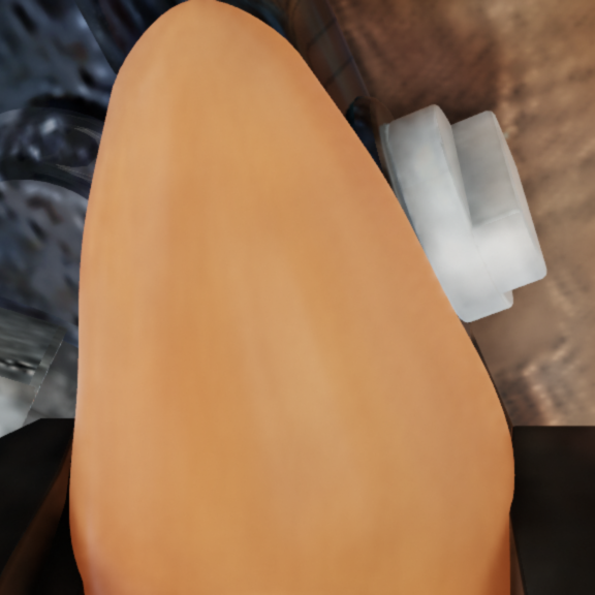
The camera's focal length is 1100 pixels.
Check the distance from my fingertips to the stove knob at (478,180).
Close to 60 mm.
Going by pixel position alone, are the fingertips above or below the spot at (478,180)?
In the picture, the fingertips are below the spot at (478,180).
